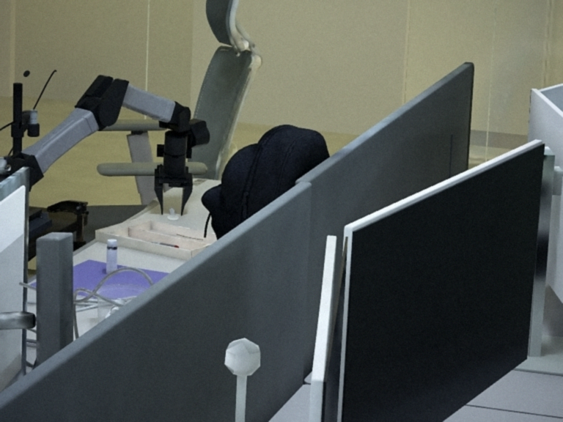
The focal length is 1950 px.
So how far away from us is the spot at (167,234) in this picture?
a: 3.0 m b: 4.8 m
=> b
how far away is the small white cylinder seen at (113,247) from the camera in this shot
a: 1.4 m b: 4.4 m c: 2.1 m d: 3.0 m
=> b
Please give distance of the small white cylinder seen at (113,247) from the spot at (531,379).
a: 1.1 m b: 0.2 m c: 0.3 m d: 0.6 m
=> a
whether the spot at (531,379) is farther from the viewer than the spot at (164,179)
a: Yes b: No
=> b
